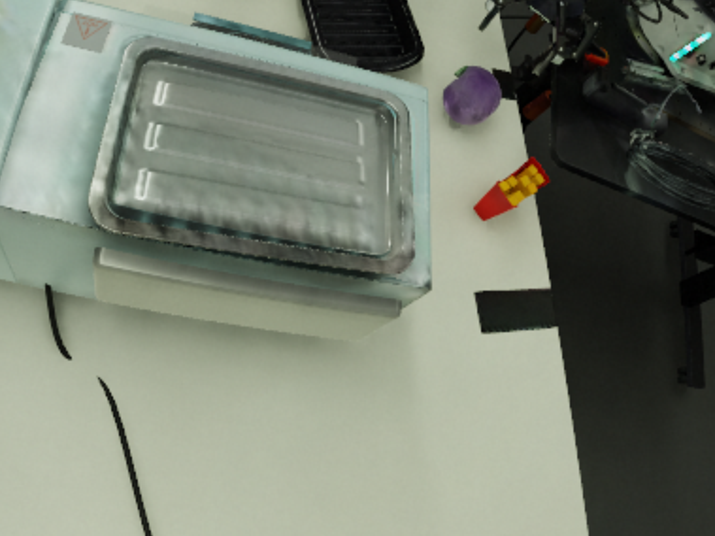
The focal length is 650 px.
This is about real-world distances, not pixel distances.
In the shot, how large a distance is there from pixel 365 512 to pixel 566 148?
523 mm

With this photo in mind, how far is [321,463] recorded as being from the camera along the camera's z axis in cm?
60.9

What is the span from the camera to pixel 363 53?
2.563ft

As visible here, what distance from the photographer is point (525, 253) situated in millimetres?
780

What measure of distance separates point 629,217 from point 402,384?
158.4cm

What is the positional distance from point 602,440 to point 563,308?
1.289 ft

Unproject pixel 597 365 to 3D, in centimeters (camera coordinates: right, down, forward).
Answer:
(66.9, 28.9, 174.3)

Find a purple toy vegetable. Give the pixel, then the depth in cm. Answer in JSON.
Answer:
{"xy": [482, 93], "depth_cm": 75.5}

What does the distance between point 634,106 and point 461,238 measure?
352 mm

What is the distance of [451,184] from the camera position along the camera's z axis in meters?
0.773

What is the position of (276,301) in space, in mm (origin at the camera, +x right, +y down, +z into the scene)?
(-59, 24, 471)

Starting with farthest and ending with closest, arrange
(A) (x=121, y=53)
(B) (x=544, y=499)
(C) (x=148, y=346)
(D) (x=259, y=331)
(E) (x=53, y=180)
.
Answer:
(B) (x=544, y=499)
(D) (x=259, y=331)
(C) (x=148, y=346)
(A) (x=121, y=53)
(E) (x=53, y=180)

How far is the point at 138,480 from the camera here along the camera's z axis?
0.543 m

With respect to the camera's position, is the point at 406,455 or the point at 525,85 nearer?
the point at 406,455

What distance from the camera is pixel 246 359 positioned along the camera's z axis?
61.6cm

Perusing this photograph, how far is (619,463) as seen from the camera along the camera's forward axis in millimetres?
1662

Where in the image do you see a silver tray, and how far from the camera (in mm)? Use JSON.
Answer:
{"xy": [214, 138], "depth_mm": 452}

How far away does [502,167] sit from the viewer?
0.812m

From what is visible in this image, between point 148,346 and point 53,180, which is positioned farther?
point 148,346
